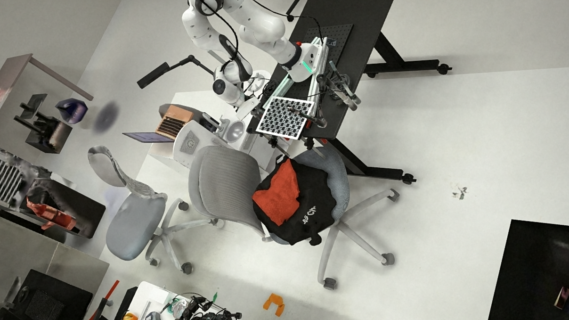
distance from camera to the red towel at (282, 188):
2.74 m
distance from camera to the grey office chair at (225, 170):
2.90 m
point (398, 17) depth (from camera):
3.91 m
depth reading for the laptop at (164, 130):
3.40 m
